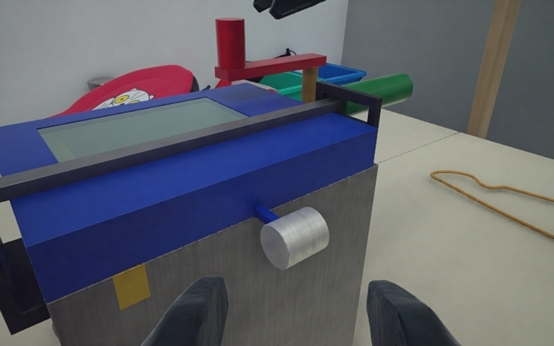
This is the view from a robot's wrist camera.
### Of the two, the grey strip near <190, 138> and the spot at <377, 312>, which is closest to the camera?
spot at <377, 312>

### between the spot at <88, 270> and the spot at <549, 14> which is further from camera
spot at <549, 14>

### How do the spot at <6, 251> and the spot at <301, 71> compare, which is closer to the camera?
spot at <6, 251>

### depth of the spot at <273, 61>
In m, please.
0.220

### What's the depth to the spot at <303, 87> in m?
0.245

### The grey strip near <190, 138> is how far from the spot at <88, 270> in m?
0.061

